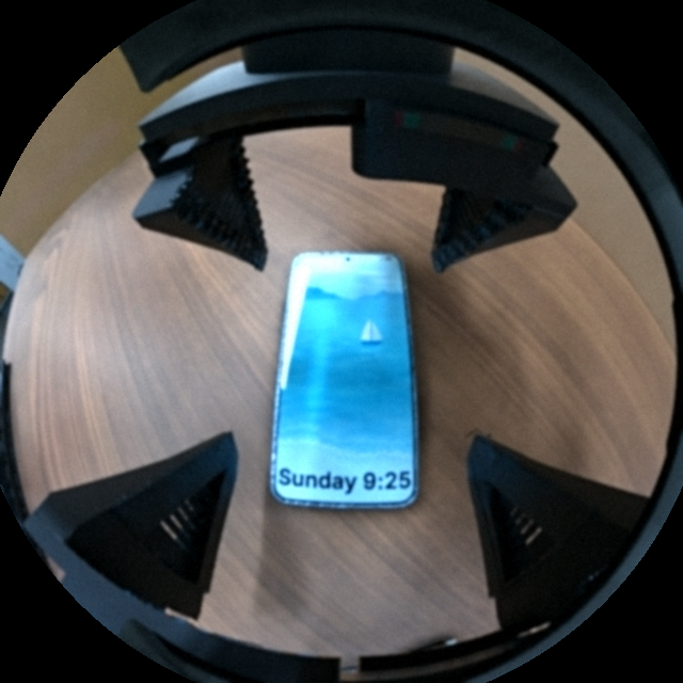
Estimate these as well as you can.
Operator: Which has the larger distance to the camera, the surface at <538, 335> or the surface at <441, 444>?
1: the surface at <538, 335>
2: the surface at <441, 444>
Robot: 1
Operator: Can you tell me which is farther away, the surface at <322, 159> or the surface at <526, 448>?
1: the surface at <526, 448>
2: the surface at <322, 159>
Robot: 2
Operator: camera to the surface at <411, 493> longer than camera to the surface at <520, 555>?
1: No
2: Yes
Robot: 2
Operator: From the camera's point of view, is the phone at <321, 382> more than 2 inches away?
1: Yes
2: No
Robot: 1
